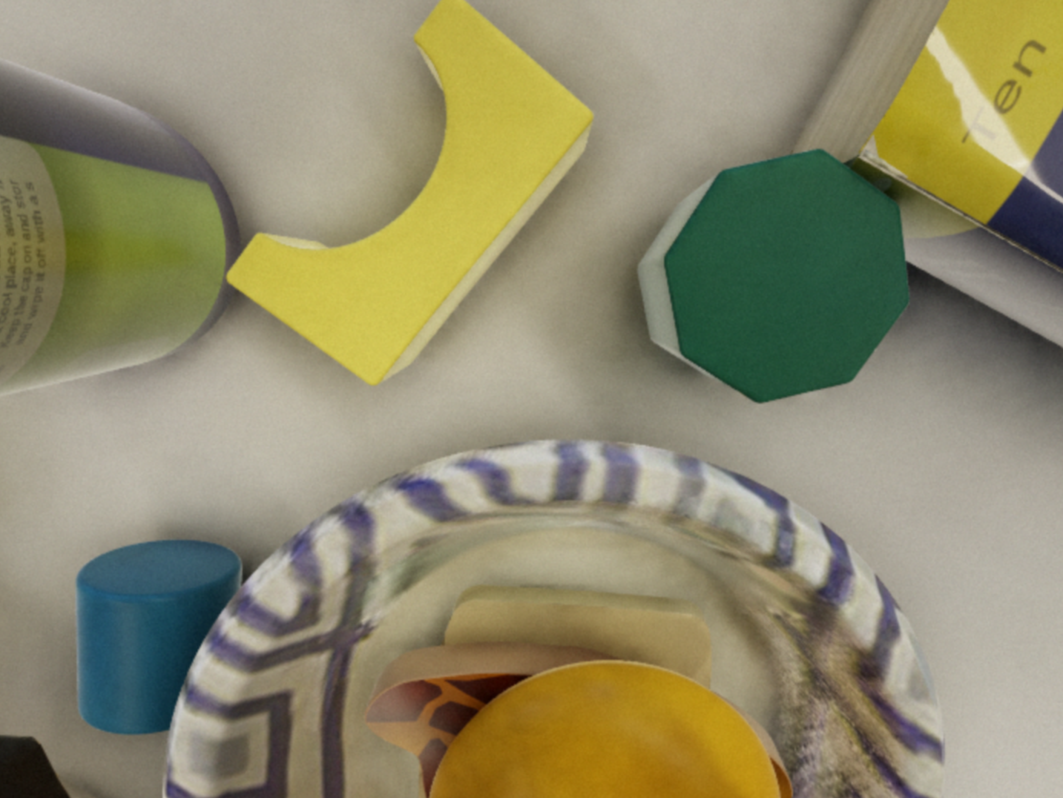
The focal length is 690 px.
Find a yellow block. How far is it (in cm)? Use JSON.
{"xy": [381, 304], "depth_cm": 11.5}
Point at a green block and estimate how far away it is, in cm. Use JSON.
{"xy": [747, 263], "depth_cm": 10.8}
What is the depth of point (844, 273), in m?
0.109
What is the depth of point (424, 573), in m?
0.147
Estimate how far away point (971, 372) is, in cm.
15.7
